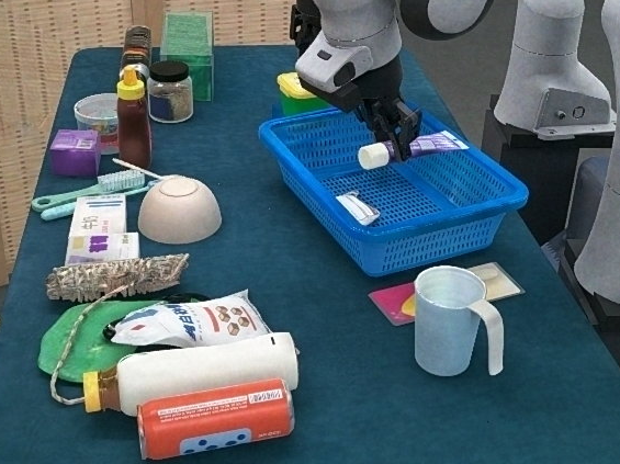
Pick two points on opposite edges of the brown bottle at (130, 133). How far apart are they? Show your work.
Real span ≈ 5.0 cm
Edges: (117, 134), (150, 132)
Span in the image = √((150 - 117)² + (134 - 132)²) = 33 px
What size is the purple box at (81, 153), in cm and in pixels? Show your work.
Real span ≈ 7.8 cm
Edges: (50, 152), (100, 154)
Span in the image = √((100 - 50)² + (154 - 152)²) = 50 px
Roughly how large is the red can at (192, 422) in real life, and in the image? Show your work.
Real span ≈ 15.0 cm
Edges: (139, 432), (292, 405)
Span in the image = √((292 - 139)² + (432 - 405)²) = 155 px
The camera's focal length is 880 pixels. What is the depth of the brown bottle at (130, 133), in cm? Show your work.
Distance = focal length · real span / span in the image = 880 · 5.0 / 33 = 133.3 cm
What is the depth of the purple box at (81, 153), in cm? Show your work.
Distance = focal length · real span / span in the image = 880 · 7.8 / 50 = 137.3 cm
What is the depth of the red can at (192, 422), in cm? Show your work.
Distance = focal length · real span / span in the image = 880 · 15.0 / 155 = 85.2 cm
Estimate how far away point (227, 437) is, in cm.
85.9
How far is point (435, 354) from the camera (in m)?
0.98
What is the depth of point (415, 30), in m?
0.94
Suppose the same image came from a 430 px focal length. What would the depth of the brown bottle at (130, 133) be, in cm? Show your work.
Distance = focal length · real span / span in the image = 430 · 5.0 / 33 = 65.2 cm
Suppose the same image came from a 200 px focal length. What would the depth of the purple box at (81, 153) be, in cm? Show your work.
Distance = focal length · real span / span in the image = 200 · 7.8 / 50 = 31.2 cm
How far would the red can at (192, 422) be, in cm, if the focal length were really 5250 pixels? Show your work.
Distance = focal length · real span / span in the image = 5250 · 15.0 / 155 = 508.1 cm
